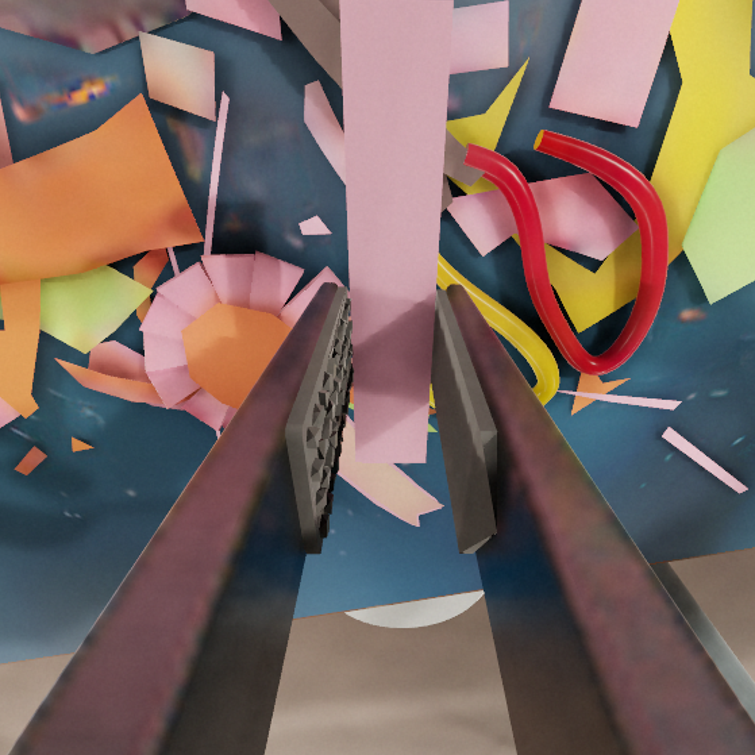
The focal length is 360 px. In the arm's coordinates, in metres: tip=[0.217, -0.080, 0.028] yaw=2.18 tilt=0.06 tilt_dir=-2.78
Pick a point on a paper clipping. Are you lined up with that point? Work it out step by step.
Paper clipping: pixel (100, 180)
Where the gripper would land: (389, 278)
Gap right in the picture: about -0.091 m
Gap up in the picture: about 0.033 m
Picture right, in the arm's axes = (cos(yaw), sin(yaw)) = (cos(2.18), sin(2.18)) = (-0.572, 0.820)
Picture up, in the arm's axes = (-sin(yaw), cos(yaw)) = (-0.820, -0.572)
Move = gap right * picture right + gap up * picture up = -0.091 * (-0.572, 0.820) + 0.033 * (-0.820, -0.572) = (0.025, -0.093) m
Goal = tip + move = (0.217, -0.080) + (0.025, -0.093) = (0.242, -0.173) m
Distance to move = sqrt(0.025^2 + (-0.093)^2) = 0.096 m
Lined up (within 0.02 m)? 0.096 >= 0.02, so no
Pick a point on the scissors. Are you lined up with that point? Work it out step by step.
Scissors: pixel (642, 199)
Where the gripper would land: (389, 278)
Gap right in the picture: about 0.081 m
Gap up in the picture: about 0.030 m
Picture right, in the arm's axes = (cos(yaw), sin(yaw)) = (cos(2.18), sin(2.18)) = (-0.572, 0.820)
Picture up, in the arm's axes = (-sin(yaw), cos(yaw)) = (-0.820, -0.572)
Move = gap right * picture right + gap up * picture up = 0.081 * (-0.572, 0.820) + 0.030 * (-0.820, -0.572) = (-0.071, 0.049) m
Goal = tip + move = (0.217, -0.080) + (-0.071, 0.049) = (0.146, -0.031) m
Distance to move = sqrt((-0.071)^2 + 0.049^2) = 0.086 m
Lined up (within 0.02 m)? 0.086 >= 0.02, so no
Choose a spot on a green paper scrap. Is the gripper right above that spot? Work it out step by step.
Green paper scrap: pixel (754, 174)
Where the gripper would land: (389, 278)
Gap right in the picture: about 0.121 m
Gap up in the picture: about 0.037 m
Picture right, in the arm's axes = (cos(yaw), sin(yaw)) = (cos(2.18), sin(2.18)) = (-0.572, 0.820)
Picture up, in the arm's axes = (-sin(yaw), cos(yaw)) = (-0.820, -0.572)
Move = gap right * picture right + gap up * picture up = 0.121 * (-0.572, 0.820) + 0.037 * (-0.820, -0.572) = (-0.100, 0.078) m
Goal = tip + move = (0.217, -0.080) + (-0.100, 0.078) = (0.117, -0.002) m
Distance to move = sqrt((-0.100)^2 + 0.078^2) = 0.127 m
Lined up (within 0.02 m)? 0.127 >= 0.02, so no
